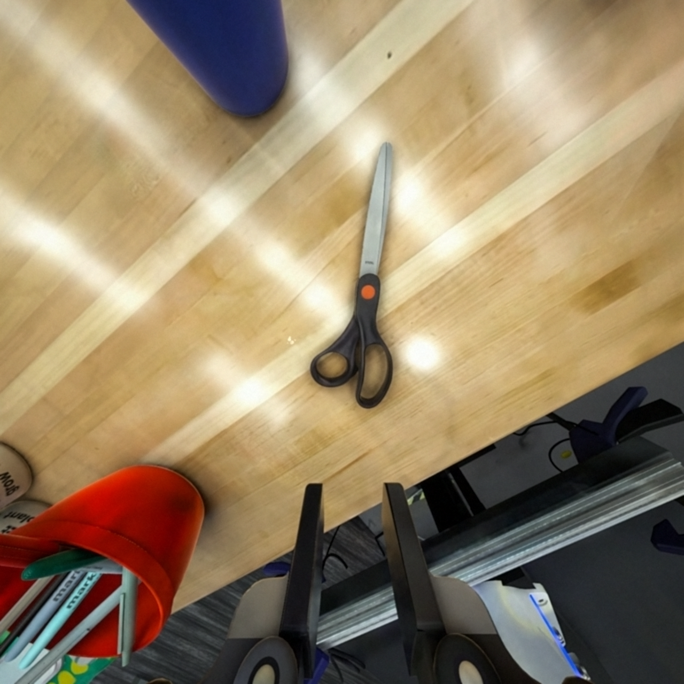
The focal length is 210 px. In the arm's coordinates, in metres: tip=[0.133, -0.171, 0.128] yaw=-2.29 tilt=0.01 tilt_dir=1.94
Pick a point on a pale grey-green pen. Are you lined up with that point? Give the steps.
Pale grey-green pen: pixel (124, 621)
Where the gripper would land: (347, 378)
Error right in the picture ~ -0.182 m
Error up in the picture ~ -0.181 m
Picture right, in the arm's axes = (cos(yaw), sin(yaw)) = (cos(-2.29), sin(-2.29)) = (-0.659, -0.752)
Picture up, in the arm's axes = (-sin(yaw), cos(yaw)) = (0.752, -0.659)
Move = error right * picture right + error up * picture up = -0.182 * (-0.659, -0.752) + (-0.181) * (0.752, -0.659) = (-0.016, 0.256) m
New position = tip + move = (0.133, -0.171) + (-0.016, 0.256) = (0.117, 0.085) m
Distance to move = sqrt((-0.016)**2 + 0.256**2) = 0.256 m
Lined up (within 0.02 m)? 0.256 >= 0.02, so no
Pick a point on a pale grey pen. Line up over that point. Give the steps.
Pale grey pen: pixel (95, 619)
Where the gripper would land: (347, 378)
Error right in the picture ~ -0.215 m
Error up in the picture ~ -0.191 m
Picture right, in the arm's axes = (cos(yaw), sin(yaw)) = (cos(-2.29), sin(-2.29)) = (-0.659, -0.752)
Picture up, in the arm's axes = (-sin(yaw), cos(yaw)) = (0.752, -0.659)
Move = error right * picture right + error up * picture up = -0.215 * (-0.659, -0.752) + (-0.191) * (0.752, -0.659) = (-0.002, 0.288) m
New position = tip + move = (0.133, -0.171) + (-0.002, 0.288) = (0.131, 0.117) m
Distance to move = sqrt((-0.002)**2 + 0.288**2) = 0.288 m
Lined up before the move (within 0.02 m)? 0.288 >= 0.02, so no
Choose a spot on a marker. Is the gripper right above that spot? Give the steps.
Marker: pixel (68, 587)
Where the gripper would land: (347, 378)
Error right in the picture ~ -0.235 m
Error up in the picture ~ -0.162 m
Picture right, in the arm's axes = (cos(yaw), sin(yaw)) = (cos(-2.29), sin(-2.29)) = (-0.659, -0.752)
Picture up, in the arm's axes = (-sin(yaw), cos(yaw)) = (0.752, -0.659)
Move = error right * picture right + error up * picture up = -0.235 * (-0.659, -0.752) + (-0.162) * (0.752, -0.659) = (0.033, 0.283) m
New position = tip + move = (0.133, -0.171) + (0.033, 0.283) = (0.166, 0.112) m
Distance to move = sqrt(0.033**2 + 0.283**2) = 0.285 m
Lined up (within 0.02 m)? 0.285 >= 0.02, so no
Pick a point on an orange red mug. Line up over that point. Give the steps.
Orange red mug: pixel (121, 516)
Where the gripper would land: (347, 378)
Error right in the picture ~ -0.177 m
Error up in the picture ~ -0.090 m
Picture right, in the arm's axes = (cos(yaw), sin(yaw)) = (cos(-2.29), sin(-2.29)) = (-0.659, -0.752)
Picture up, in the arm's axes = (-sin(yaw), cos(yaw)) = (0.752, -0.659)
Move = error right * picture right + error up * picture up = -0.177 * (-0.659, -0.752) + (-0.090) * (0.752, -0.659) = (0.049, 0.192) m
New position = tip + move = (0.133, -0.171) + (0.049, 0.192) = (0.182, 0.021) m
Distance to move = sqrt(0.049**2 + 0.192**2) = 0.198 m
Lined up before the move (within 0.02 m)? 0.198 >= 0.02, so no
